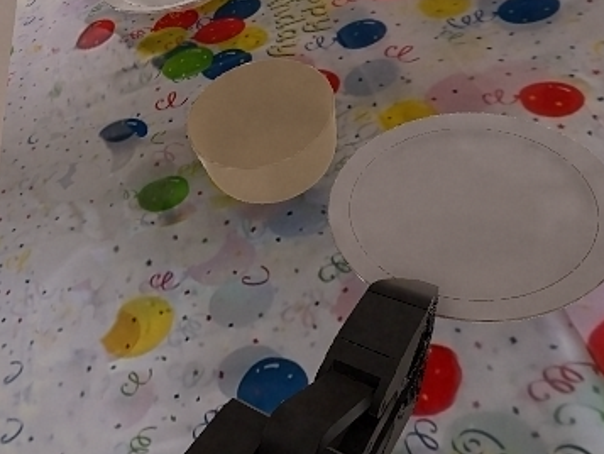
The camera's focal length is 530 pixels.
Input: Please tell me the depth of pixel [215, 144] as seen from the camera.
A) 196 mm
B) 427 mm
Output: B) 427 mm
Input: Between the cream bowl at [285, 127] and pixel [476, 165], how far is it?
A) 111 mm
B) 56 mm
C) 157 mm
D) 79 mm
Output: C) 157 mm
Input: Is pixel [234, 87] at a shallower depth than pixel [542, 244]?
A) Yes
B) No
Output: B) No
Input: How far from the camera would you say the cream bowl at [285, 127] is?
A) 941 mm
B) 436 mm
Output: B) 436 mm
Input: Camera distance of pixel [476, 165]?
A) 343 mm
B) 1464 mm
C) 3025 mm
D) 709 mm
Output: A) 343 mm
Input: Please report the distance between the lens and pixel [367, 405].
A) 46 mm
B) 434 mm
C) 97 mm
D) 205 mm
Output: D) 205 mm
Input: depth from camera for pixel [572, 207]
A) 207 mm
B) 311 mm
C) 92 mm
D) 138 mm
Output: B) 311 mm
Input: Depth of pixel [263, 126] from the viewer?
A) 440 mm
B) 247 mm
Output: A) 440 mm
